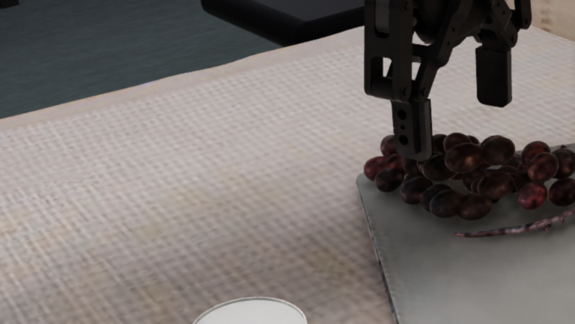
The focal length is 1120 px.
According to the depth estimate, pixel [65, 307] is 66.2 cm from the camera.
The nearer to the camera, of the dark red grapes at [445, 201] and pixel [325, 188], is the dark red grapes at [445, 201].
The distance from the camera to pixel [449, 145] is 69.1 cm.
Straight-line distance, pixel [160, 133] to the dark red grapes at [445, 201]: 30.4 cm.
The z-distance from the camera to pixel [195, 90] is 98.1 cm.
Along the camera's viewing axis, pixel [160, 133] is 89.8 cm out.
